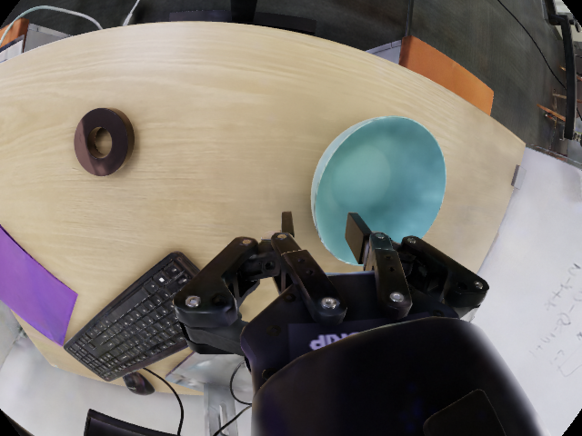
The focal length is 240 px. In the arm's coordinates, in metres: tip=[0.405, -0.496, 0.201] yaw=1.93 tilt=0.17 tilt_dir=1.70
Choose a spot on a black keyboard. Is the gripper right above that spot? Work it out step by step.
Black keyboard: pixel (114, 334)
Where the gripper would land: (288, 178)
Gap right in the picture ≈ -0.306 m
Gap up in the picture ≈ -0.239 m
Picture right, in the arm's axes = (cos(yaw), sin(yaw)) = (cos(1.93), sin(1.93)) = (-0.352, 0.936)
Picture up, in the arm's axes = (-sin(yaw), cos(yaw)) = (-0.936, -0.352)
Move = gap right × picture right + gap up × picture up = -0.306 × (-0.352, 0.936) + (-0.239) × (-0.936, -0.352) = (0.331, -0.202) m
Goal = tip + move = (0.405, -0.496) + (0.331, -0.202) = (0.736, -0.698) m
Distance to move = √(0.331² + (-0.202)²) = 0.388 m
Lined up (within 0.02 m)? 0.388 ≥ 0.02, so no
